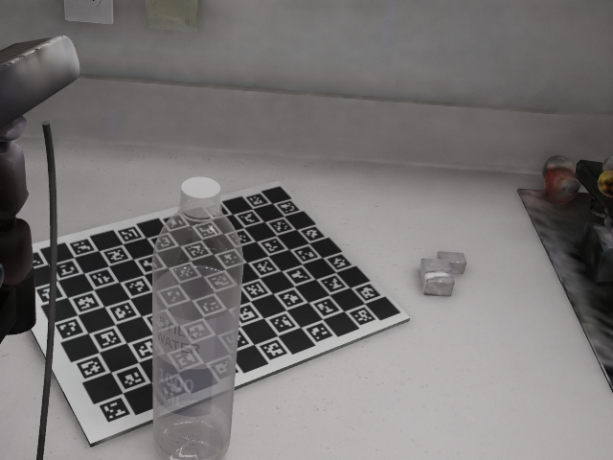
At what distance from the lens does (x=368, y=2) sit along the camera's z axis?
44.29 inches

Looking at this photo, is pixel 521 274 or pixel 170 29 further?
pixel 170 29

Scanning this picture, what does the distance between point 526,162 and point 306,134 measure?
1.133 ft

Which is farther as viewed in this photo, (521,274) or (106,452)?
(521,274)

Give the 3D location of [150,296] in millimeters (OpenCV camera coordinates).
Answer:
(-175, 75, 921)

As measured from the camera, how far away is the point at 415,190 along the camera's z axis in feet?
3.935

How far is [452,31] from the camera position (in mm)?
1154

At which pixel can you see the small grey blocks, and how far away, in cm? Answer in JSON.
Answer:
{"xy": [444, 269], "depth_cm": 100.7}

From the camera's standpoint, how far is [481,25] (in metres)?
1.151

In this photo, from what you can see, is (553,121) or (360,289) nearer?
(360,289)

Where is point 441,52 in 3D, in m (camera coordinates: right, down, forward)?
(0.193, -0.254, 1.172)

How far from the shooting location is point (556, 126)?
123.5 cm

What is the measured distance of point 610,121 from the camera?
1.233 m

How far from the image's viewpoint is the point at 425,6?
1.131m

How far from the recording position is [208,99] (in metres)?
1.184

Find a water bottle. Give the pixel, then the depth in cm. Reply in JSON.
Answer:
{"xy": [192, 397], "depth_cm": 68.7}

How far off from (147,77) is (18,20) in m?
0.188

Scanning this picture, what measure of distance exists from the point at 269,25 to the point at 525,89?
0.390 meters

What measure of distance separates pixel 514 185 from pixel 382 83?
25.5 centimetres
